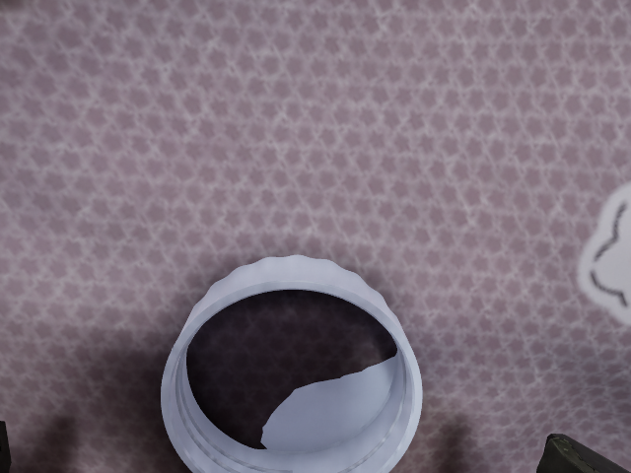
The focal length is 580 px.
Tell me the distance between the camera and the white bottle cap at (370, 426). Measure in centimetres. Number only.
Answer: 13.1
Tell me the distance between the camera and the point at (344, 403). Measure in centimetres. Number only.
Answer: 13.1
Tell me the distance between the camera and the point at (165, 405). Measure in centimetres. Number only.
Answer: 11.1
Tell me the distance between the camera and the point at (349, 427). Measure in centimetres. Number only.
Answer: 13.2
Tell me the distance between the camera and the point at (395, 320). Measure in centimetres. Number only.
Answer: 11.7
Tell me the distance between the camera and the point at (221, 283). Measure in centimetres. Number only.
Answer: 11.9
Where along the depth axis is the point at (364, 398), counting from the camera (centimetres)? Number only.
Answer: 13.0
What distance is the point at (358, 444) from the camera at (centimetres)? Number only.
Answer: 12.9
